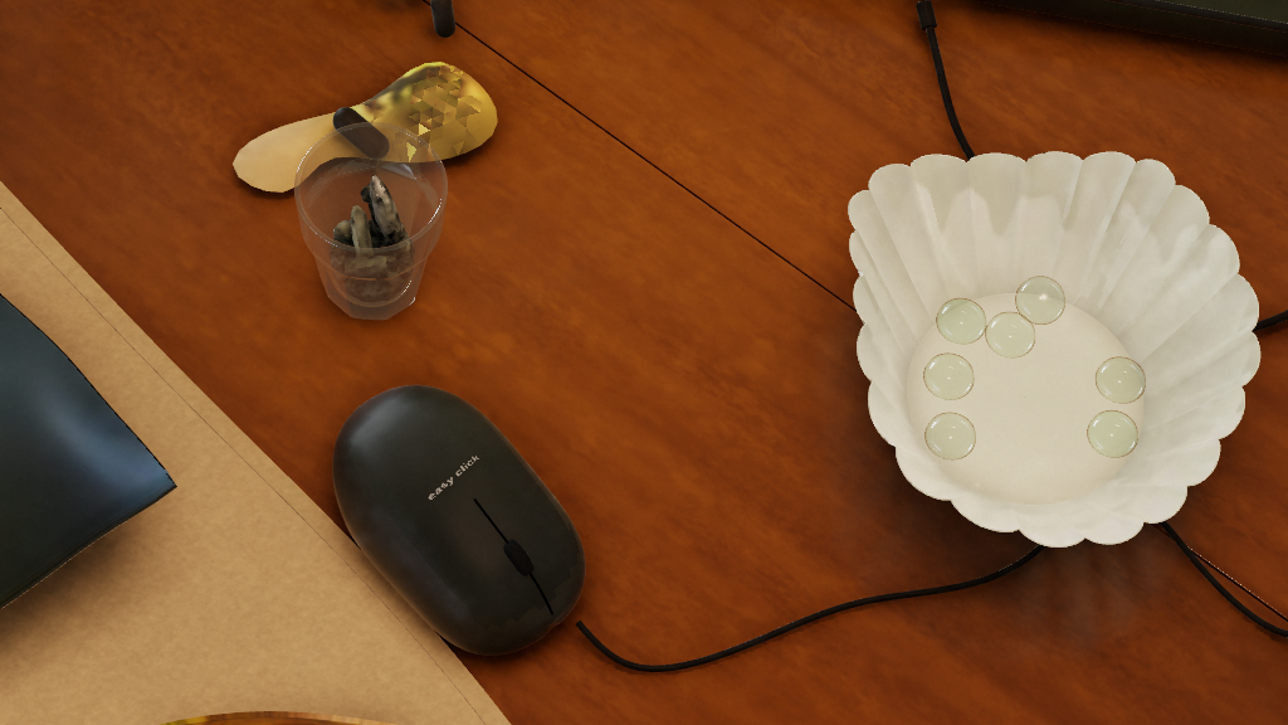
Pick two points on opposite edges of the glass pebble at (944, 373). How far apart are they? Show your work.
True size ≈ 1.8 cm
Edge pixels: (927, 365), (972, 387)
Size in the image = sqrt((972 - 927)^2 + (387 - 365)^2) = 50 px
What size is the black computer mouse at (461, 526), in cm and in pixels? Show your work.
True size ≈ 10.3 cm
Edge pixels: (359, 406), (549, 630)
Size in the image = sqrt((549 - 359)^2 + (630 - 406)^2) = 294 px
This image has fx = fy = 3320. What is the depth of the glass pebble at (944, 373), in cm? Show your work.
Depth = focal length * true size / size in the image = 3320 * 1.8 / 50 = 119.5 cm
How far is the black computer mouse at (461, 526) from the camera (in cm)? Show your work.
Depth = focal length * true size / size in the image = 3320 * 10.3 / 294 = 116.3 cm
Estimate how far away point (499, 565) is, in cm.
109.8
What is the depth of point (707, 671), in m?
1.117
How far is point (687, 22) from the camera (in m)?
1.240
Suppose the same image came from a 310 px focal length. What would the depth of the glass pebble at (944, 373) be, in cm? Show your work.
Depth = focal length * true size / size in the image = 310 * 1.8 / 50 = 11.2 cm
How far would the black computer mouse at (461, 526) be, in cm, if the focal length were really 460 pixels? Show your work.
Depth = focal length * true size / size in the image = 460 * 10.3 / 294 = 16.1 cm
